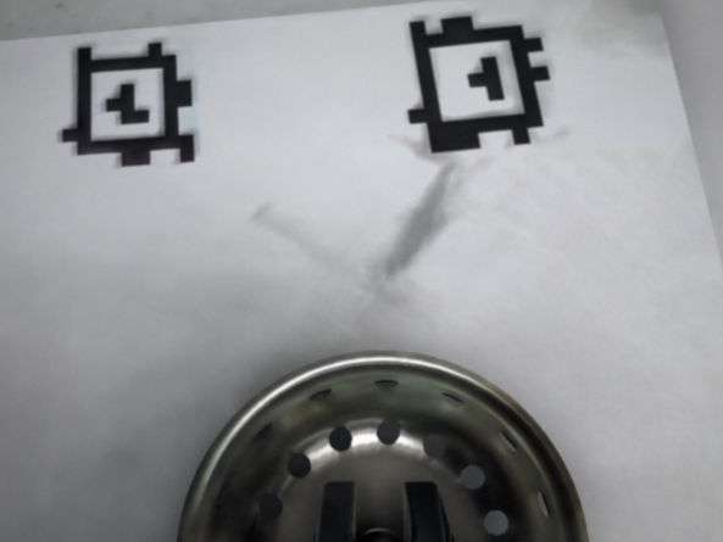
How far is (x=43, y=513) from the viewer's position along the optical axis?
218 millimetres

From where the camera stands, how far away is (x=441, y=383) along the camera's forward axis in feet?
0.605

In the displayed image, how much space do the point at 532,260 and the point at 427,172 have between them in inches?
1.53

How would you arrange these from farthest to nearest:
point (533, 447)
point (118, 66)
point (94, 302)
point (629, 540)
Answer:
point (118, 66) > point (94, 302) > point (629, 540) > point (533, 447)

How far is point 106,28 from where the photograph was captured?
26.4 centimetres

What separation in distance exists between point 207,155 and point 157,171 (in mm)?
15

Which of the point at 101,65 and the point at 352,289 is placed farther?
the point at 101,65

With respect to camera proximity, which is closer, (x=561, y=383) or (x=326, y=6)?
(x=561, y=383)

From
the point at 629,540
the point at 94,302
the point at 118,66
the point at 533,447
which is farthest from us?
the point at 118,66

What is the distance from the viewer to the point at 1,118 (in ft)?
0.829

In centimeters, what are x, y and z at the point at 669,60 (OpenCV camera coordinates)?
(9.1, -6.2, 25.5)

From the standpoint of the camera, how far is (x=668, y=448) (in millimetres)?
221

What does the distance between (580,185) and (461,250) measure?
3.9cm

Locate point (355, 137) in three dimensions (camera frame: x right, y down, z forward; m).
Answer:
(-0.002, -0.039, 0.250)

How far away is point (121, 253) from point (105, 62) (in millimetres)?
61

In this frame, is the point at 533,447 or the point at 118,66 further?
the point at 118,66

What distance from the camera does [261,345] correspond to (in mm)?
231

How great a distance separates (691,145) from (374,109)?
9.1 centimetres

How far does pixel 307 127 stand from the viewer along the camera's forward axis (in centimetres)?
25.2

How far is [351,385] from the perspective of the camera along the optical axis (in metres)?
0.196

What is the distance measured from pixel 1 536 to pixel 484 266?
0.464ft

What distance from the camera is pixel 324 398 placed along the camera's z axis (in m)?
0.198

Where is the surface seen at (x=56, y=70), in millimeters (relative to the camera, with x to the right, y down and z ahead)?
(-90, -60, 258)
